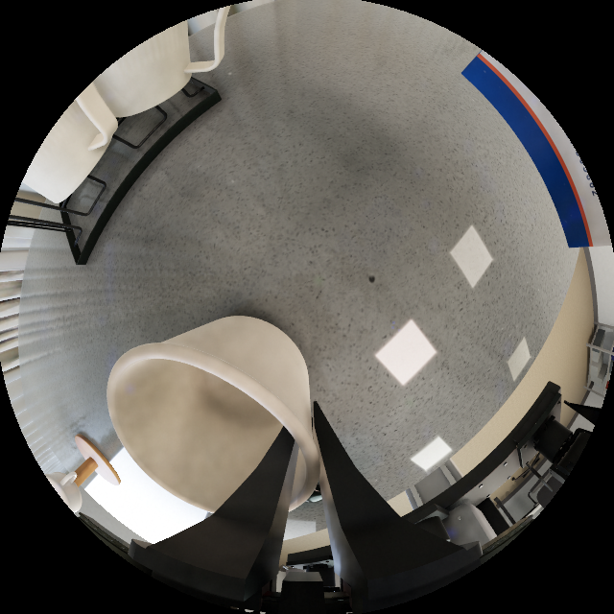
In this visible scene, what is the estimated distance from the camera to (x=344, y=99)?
4.86 inches

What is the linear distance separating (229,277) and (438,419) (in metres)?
0.229

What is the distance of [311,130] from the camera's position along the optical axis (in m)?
0.130

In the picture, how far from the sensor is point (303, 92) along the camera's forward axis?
12.3cm

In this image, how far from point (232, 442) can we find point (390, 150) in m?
0.249

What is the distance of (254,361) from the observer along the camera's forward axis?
0.072m

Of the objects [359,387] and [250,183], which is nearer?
[250,183]

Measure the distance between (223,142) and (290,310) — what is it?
15.0cm

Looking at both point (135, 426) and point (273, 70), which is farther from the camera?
point (273, 70)

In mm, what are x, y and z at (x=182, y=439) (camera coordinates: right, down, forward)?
(-76, 81, 99)

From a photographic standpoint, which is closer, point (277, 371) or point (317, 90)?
point (277, 371)

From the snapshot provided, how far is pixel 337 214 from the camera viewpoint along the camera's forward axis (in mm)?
140

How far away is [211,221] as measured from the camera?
5.54 inches

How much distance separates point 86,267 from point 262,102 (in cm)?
24.7

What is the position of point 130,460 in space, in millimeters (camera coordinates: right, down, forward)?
(-264, 231, 183)

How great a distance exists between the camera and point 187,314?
151mm

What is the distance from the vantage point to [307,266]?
14.5 centimetres
